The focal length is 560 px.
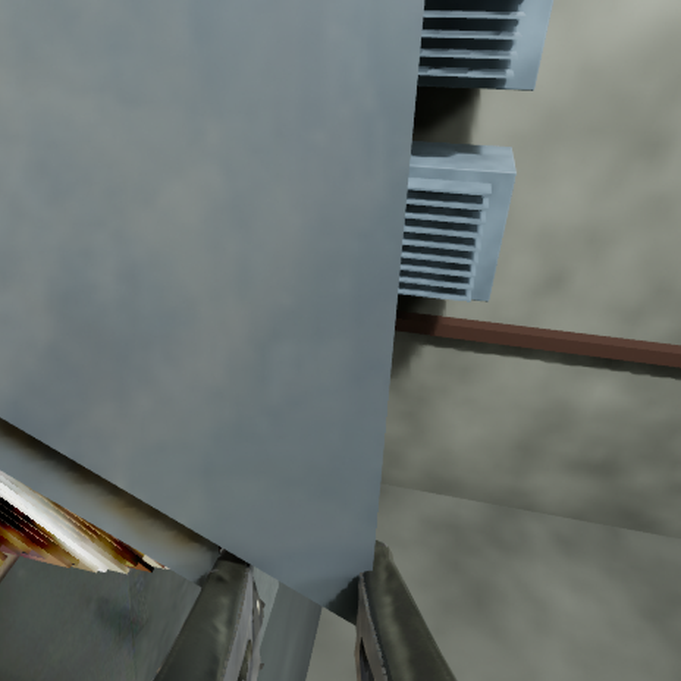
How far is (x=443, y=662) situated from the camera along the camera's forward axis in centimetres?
6.9

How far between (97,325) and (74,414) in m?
0.015

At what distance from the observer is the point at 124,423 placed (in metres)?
0.069

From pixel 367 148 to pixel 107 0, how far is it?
0.077 feet

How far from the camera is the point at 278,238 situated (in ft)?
0.177

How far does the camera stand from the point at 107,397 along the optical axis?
0.066 meters

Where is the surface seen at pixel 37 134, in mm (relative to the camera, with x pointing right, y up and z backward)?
(-27, 18, -48)

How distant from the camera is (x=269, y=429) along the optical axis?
69 mm

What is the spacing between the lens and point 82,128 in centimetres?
4.8

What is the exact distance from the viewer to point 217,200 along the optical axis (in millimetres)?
52

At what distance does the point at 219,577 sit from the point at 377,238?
5.9cm

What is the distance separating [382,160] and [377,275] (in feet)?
0.037

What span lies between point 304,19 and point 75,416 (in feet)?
0.171

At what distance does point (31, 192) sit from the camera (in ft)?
0.168

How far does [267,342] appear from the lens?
61 mm

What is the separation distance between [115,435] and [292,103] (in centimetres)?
4.7

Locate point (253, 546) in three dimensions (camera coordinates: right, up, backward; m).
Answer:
(-0.013, -0.031, -0.084)

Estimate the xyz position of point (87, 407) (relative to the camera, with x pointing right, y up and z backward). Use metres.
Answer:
(-0.031, -0.008, -0.067)
